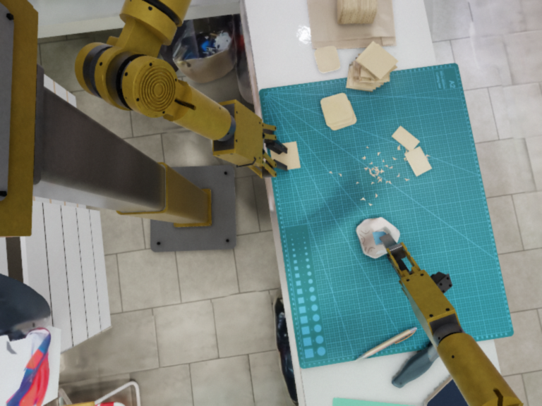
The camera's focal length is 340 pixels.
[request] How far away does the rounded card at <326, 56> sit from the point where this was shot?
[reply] Close to 751 mm.
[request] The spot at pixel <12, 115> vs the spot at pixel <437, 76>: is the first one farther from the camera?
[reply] no
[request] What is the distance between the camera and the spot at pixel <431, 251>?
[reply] Roughly 710 mm.
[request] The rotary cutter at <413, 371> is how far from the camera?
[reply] Maybe 672 mm.
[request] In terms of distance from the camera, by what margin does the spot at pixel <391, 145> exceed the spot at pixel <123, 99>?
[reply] Roughly 365 mm farther from the camera.
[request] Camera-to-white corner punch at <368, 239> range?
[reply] Depth: 688 mm.
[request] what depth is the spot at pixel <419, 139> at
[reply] I'd say 735 mm.
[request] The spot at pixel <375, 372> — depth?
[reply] 688 mm or so.
